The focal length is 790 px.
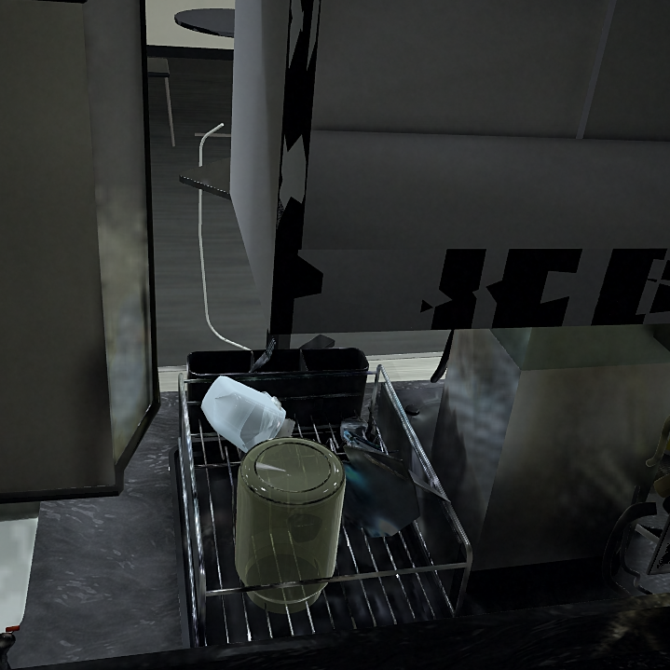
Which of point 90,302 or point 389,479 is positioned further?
point 389,479

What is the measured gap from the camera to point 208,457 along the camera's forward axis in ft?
3.743

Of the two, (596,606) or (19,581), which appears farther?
(19,581)

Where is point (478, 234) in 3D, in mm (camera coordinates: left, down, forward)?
(-111, -78, 615)

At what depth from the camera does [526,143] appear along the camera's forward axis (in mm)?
853

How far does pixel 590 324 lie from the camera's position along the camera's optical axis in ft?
2.137

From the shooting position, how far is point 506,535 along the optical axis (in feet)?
3.102

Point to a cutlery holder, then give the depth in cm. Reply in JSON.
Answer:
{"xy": [343, 363], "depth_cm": 119.1}

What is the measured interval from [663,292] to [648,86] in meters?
0.344

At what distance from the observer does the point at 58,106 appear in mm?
474

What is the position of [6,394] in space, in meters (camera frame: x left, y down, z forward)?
(0.234, 0.043, 0.566)

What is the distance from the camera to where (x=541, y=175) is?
0.759m

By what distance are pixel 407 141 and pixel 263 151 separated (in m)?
0.265

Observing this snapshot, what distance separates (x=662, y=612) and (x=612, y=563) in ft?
0.395

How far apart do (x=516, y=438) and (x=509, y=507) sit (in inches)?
4.05

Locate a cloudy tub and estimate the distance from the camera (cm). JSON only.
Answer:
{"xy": [225, 408], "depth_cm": 96.8}

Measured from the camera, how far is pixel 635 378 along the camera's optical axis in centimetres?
86.2

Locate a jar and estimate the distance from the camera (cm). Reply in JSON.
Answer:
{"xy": [298, 528], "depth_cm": 79.0}

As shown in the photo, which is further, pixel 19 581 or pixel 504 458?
pixel 19 581

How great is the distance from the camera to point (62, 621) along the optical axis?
0.901m
